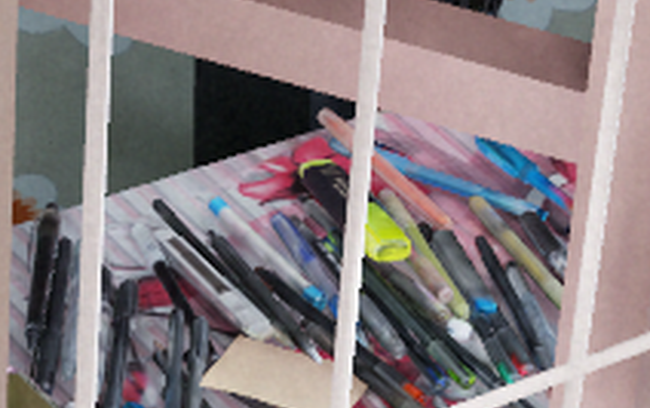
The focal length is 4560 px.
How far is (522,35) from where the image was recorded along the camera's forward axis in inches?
70.26

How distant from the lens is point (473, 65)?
1770mm

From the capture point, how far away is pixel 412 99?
5.878 ft

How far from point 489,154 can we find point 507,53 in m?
0.980

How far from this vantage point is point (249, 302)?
102.82 inches

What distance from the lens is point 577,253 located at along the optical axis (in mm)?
1806

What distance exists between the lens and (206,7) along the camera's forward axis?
5.912 ft

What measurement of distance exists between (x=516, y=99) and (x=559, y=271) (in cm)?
88.4

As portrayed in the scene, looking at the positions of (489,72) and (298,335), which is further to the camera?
(298,335)

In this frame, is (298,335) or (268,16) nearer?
(268,16)

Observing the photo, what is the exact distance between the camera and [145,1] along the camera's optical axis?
71.33 inches

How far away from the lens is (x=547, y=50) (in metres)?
1.778

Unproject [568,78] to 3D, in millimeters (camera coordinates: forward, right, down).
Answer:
(1765, 94, -48)

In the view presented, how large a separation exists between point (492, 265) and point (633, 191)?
878 millimetres

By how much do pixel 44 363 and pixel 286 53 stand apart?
783mm

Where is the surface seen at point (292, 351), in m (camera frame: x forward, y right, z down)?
(2.590, -0.018, 0.084)
